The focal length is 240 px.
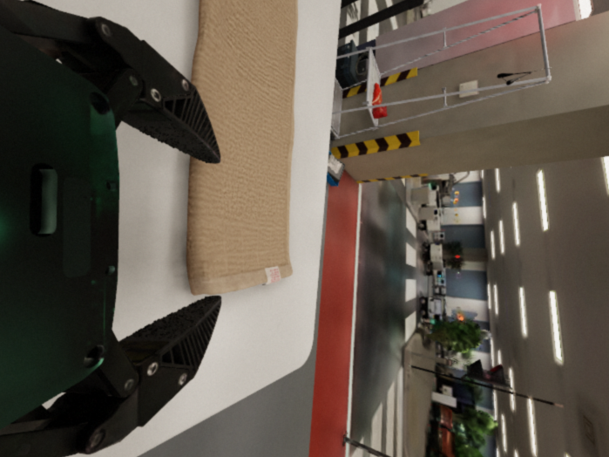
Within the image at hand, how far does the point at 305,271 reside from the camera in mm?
411

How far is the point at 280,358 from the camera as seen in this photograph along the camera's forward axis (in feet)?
1.165

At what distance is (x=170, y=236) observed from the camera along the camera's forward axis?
0.222 meters

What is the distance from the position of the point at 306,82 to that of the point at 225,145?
0.813ft

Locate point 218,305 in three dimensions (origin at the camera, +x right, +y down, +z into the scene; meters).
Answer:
(-0.059, 0.052, 0.167)

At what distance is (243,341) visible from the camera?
0.968 feet

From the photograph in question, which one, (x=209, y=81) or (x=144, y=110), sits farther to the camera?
(x=209, y=81)

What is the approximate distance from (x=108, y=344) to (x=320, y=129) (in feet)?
1.494

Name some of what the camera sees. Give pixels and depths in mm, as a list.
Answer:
- rack [368, 105]: 1849 mm

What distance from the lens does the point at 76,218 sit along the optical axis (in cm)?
6.3

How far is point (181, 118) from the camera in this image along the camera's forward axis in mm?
122

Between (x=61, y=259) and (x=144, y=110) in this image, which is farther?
(x=144, y=110)

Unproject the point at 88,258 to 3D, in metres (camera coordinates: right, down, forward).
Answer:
(-0.057, 0.008, 0.066)

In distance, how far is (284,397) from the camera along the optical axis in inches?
65.56

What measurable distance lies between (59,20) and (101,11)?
0.528 ft

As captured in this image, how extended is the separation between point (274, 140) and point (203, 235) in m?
0.170

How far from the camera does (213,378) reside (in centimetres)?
26.1
